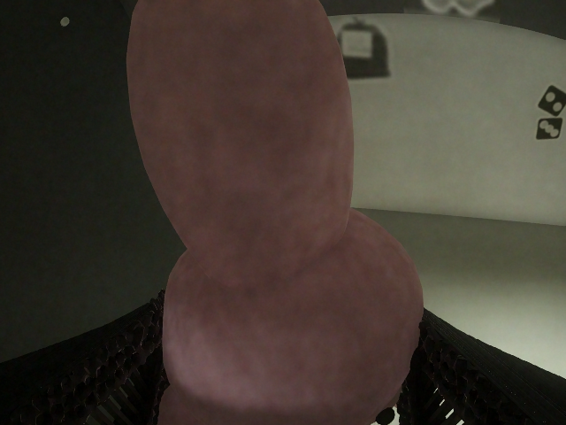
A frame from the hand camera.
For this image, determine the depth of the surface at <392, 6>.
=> It's about 12.0 cm away.
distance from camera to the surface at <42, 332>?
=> The camera is 11.9 cm from the surface at <42, 332>.
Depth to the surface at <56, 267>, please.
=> Somewhere near 13.3 cm.
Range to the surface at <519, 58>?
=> Estimated at 11.4 cm.
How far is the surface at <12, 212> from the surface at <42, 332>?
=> Roughly 7.8 cm.
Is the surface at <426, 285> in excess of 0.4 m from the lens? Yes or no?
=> no
